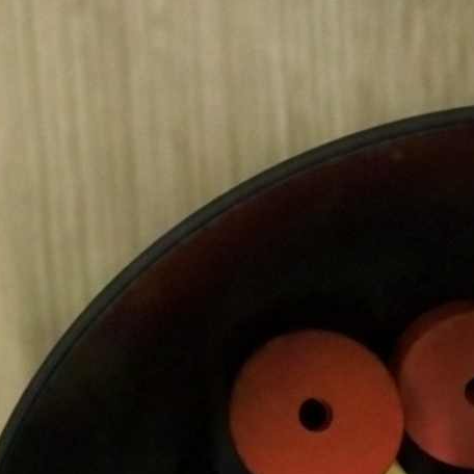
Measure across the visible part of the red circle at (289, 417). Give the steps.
Actual span ≈ 3.6 cm
Endpoints: (228, 417), (403, 417)
Apparent span = 403 − 228 = 175 px
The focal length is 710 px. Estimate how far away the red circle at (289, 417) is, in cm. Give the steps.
Distance from the camera = focal length × actual span / apparent span = 710 × 3.6 / 175 = 14.6 cm
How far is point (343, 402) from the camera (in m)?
0.15
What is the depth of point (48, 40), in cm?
16.1
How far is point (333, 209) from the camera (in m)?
0.14
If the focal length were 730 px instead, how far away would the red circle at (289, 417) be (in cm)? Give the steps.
Distance from the camera = focal length × actual span / apparent span = 730 × 3.6 / 175 = 15.0 cm
